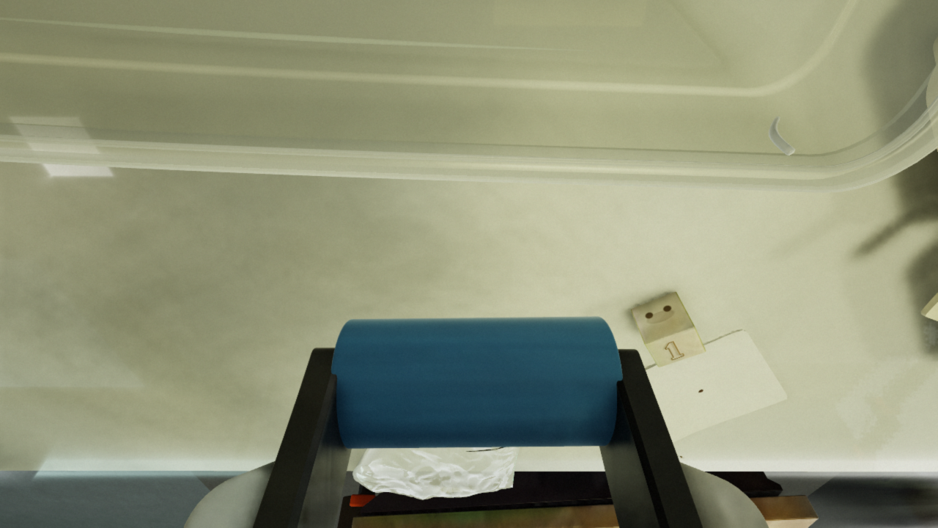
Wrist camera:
The sideways correction needed to align the end effector with the wooden cube is 0.117 m to the right.
The z-distance from the camera to the wooden cube is 0.268 m.
